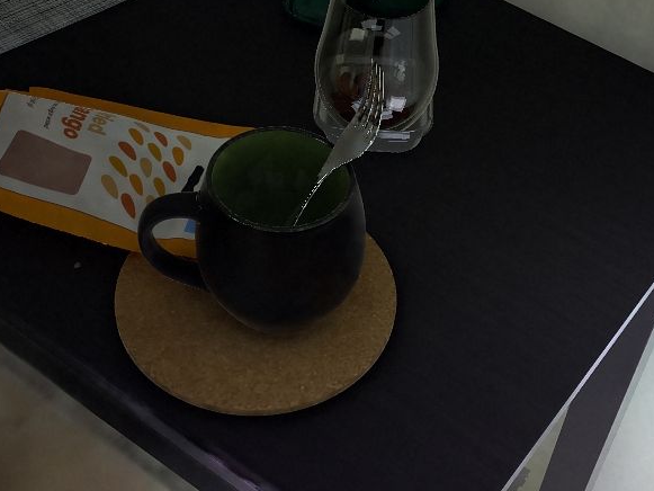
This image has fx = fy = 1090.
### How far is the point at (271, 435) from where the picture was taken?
0.661 m

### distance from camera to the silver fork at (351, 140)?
0.645 m

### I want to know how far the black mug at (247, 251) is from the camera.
0.623 m

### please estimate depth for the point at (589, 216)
0.789 m

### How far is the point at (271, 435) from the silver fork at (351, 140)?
0.184 m

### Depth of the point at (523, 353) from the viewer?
0.706 m

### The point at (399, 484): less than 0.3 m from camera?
No

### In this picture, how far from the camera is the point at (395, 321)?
0.720 m

